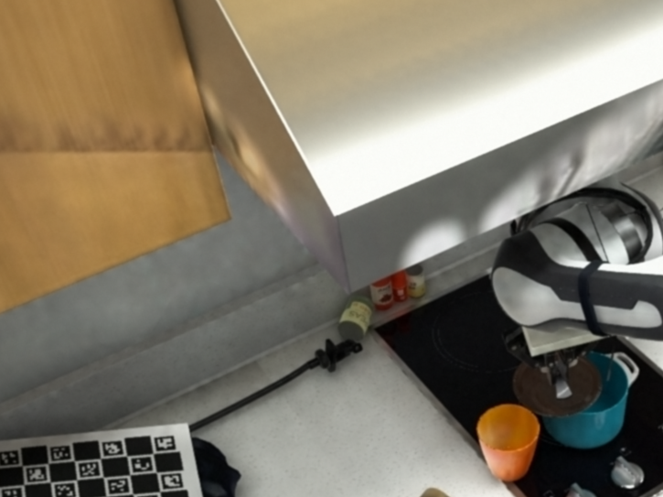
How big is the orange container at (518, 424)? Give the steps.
Real span ≈ 9.9 cm
Edge pixels: (502, 404), (520, 478)
Apparent span = sqrt((520 - 502)^2 + (478 - 404)^2) = 76 px
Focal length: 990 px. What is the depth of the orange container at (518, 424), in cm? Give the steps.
Depth = focal length * real span / apparent span = 990 * 9.9 / 76 = 129.0 cm
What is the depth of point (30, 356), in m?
1.278
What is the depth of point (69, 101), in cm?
75.3
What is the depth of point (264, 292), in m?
1.426
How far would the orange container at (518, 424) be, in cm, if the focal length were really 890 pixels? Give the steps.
Depth = focal length * real span / apparent span = 890 * 9.9 / 76 = 115.9 cm
